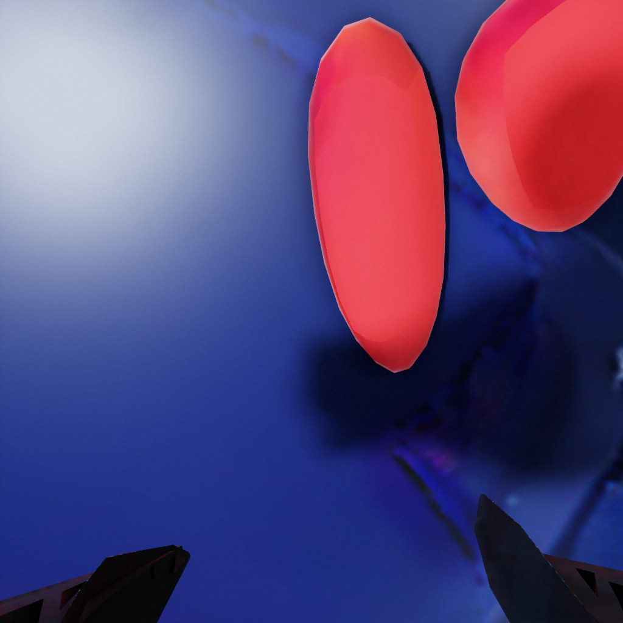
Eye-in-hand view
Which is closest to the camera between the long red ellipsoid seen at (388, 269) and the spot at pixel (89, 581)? I'd say the spot at pixel (89, 581).
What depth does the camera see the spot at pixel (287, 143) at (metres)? 0.196 metres, roughly.
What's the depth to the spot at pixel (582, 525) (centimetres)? It's 24.2 centimetres away.
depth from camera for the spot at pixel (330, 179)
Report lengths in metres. It's 0.174 metres away.
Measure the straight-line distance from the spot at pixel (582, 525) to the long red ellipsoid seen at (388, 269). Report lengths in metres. Around 0.143 metres, point to point.
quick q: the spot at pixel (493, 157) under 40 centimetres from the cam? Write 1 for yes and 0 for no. 1
